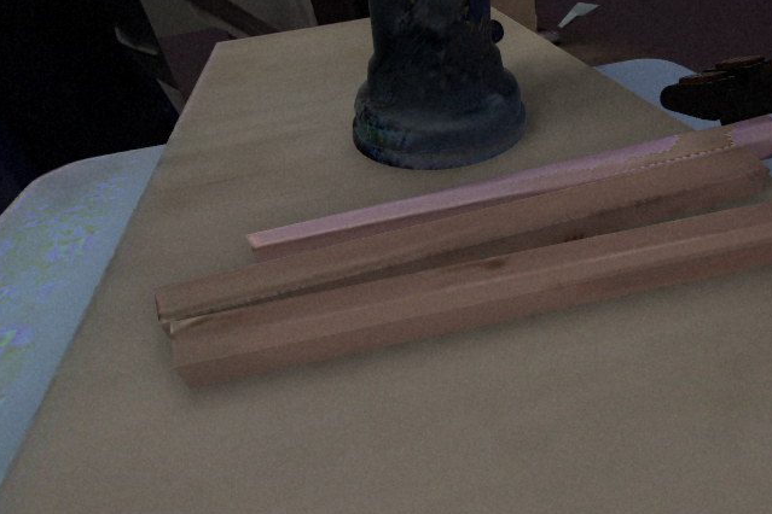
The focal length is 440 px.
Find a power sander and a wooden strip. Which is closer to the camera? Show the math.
Power sander: at (427, 111), depth ≈ 24.8 cm
Wooden strip: at (290, 327), depth ≈ 15.9 cm
Comparison: 15.9 < 24.8
Closer to the camera: wooden strip
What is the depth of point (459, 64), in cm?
24.4
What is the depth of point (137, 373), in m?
0.166
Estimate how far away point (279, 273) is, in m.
0.182
